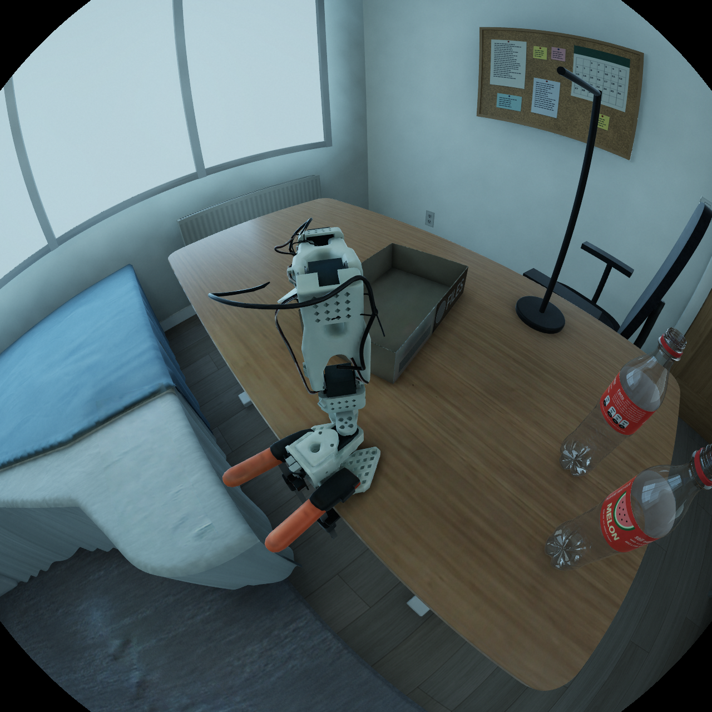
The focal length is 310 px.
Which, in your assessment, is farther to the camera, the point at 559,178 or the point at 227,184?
the point at 227,184

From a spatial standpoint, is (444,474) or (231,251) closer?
(444,474)

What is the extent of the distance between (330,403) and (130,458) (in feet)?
2.088

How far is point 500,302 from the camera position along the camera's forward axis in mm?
615

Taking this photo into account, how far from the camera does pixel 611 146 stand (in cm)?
85.0

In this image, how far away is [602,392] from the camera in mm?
429

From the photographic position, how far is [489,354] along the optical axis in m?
0.507

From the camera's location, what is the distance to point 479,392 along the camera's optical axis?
451 millimetres

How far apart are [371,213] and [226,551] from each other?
108.3 cm

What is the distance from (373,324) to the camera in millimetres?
569

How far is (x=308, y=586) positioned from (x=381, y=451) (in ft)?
2.587

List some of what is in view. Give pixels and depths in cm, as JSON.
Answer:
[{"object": "clear bottle", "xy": [641, 386], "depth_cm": 20.9}]

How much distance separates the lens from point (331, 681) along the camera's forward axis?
0.559m

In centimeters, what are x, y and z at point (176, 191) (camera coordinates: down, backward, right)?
(-93.8, -136.0, -102.7)

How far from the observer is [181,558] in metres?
0.445

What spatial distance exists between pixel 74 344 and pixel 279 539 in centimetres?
127.1

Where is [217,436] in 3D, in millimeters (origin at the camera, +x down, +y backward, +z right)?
(357, -1231, -616)

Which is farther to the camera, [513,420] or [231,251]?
[231,251]
